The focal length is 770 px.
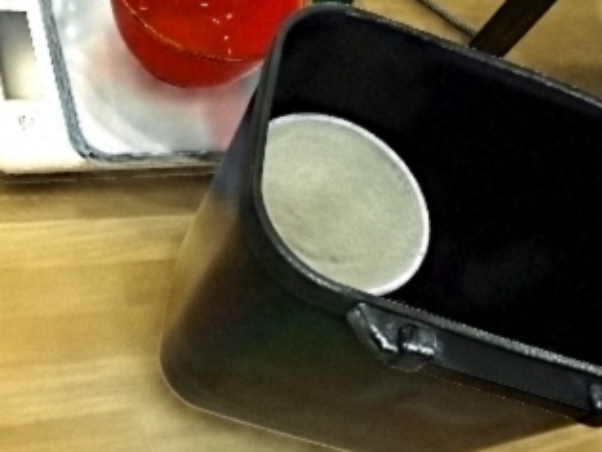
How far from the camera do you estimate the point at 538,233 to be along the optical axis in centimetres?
40.2

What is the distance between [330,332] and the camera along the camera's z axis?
270 mm

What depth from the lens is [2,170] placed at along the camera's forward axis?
383mm

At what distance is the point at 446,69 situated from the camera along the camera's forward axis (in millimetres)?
333

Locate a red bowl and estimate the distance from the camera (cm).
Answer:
(225, 8), 47.7 cm

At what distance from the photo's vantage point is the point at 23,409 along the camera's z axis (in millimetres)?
343

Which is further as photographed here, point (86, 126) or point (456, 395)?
point (86, 126)

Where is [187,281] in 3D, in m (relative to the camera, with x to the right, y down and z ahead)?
(-0.050, 0.025, 0.334)

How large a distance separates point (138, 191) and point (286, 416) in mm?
157

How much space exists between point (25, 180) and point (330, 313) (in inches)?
8.37

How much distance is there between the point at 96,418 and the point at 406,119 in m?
0.198

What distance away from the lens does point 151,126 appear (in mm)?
423

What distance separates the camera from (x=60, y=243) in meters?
0.394

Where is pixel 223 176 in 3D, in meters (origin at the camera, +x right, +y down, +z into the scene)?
(-0.032, -0.020, 0.317)

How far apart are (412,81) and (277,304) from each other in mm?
126

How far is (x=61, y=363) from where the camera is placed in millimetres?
362
